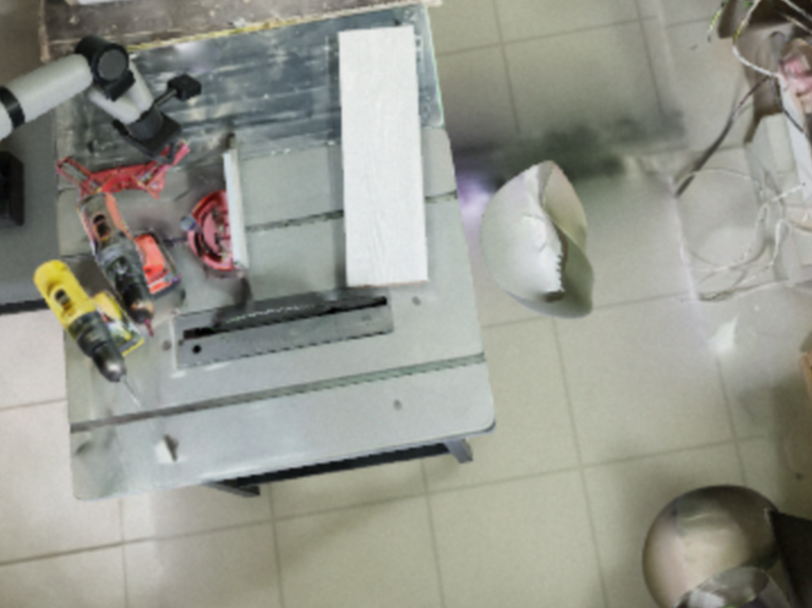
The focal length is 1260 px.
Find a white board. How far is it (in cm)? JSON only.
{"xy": [390, 247], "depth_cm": 205.1}
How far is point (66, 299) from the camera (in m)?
1.856
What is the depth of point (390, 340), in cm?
202.4
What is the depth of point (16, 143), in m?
2.915
